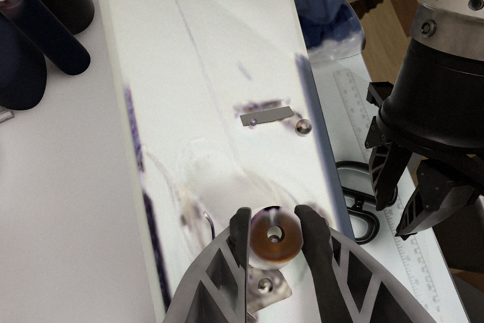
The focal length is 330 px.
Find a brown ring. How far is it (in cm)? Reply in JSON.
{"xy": [291, 250], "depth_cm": 12.1}
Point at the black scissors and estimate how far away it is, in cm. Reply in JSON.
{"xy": [373, 223], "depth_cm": 35.5}
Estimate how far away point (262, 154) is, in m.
0.157
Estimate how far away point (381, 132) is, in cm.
27.9
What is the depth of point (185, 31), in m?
0.173
